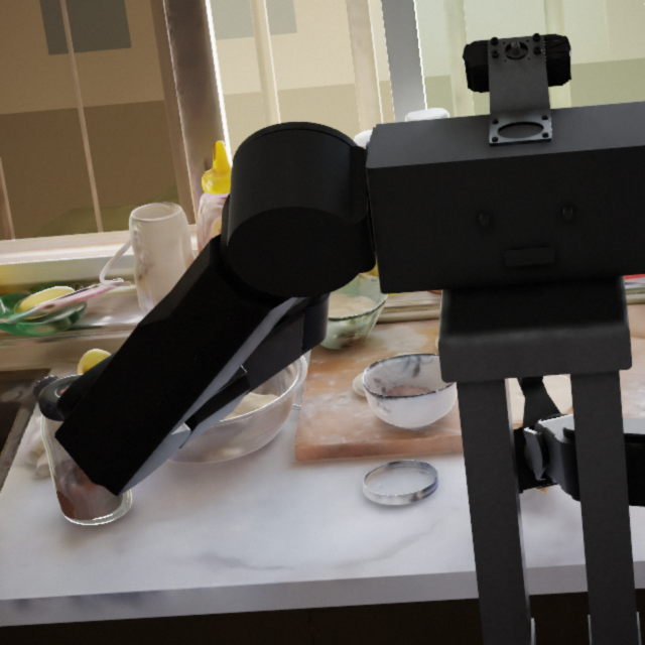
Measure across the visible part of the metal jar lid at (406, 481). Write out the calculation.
Real size ≈ 8.8 cm
Edges: (362, 486), (438, 478)
Size in the image = √((438 - 362)² + (486 - 478)²) = 76 px
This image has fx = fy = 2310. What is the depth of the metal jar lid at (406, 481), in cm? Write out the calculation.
Depth = focal length × real size / size in the image = 2310 × 8.8 / 76 = 267.5 cm
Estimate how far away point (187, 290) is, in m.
2.071
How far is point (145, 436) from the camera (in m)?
2.191
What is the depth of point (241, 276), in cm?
201.1
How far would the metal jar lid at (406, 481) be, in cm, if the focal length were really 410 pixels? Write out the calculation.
Depth = focal length × real size / size in the image = 410 × 8.8 / 76 = 47.5 cm
